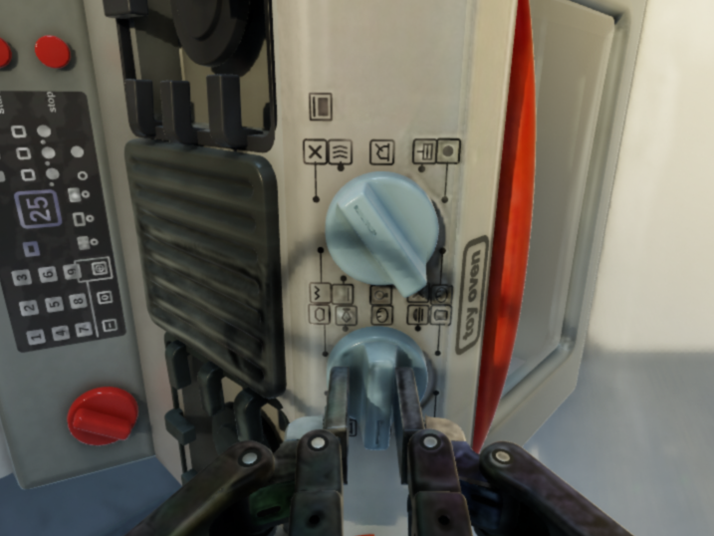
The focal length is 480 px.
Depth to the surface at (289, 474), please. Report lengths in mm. 131 mm
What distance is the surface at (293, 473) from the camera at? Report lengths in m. 0.132 m
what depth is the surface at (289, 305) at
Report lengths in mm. 193 mm
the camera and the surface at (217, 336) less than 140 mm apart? no
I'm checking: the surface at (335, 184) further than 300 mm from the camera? no
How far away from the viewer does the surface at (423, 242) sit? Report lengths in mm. 167 mm
